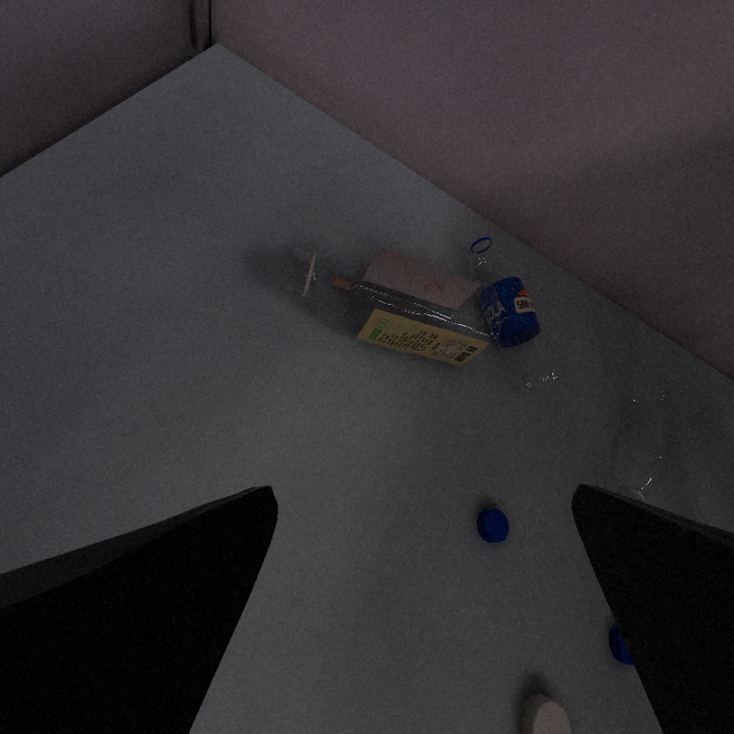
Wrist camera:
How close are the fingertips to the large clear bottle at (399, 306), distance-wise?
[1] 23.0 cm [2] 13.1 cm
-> 1
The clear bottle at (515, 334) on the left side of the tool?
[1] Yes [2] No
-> 2
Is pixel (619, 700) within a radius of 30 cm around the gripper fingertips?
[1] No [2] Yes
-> 1
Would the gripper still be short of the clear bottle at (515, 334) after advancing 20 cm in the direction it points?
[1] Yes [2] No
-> 1
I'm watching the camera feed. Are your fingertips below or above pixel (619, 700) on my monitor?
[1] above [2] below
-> 1
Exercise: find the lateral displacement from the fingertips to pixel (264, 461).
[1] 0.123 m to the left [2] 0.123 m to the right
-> 1
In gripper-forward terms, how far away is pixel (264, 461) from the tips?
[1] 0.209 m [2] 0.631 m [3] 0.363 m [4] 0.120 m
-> 4
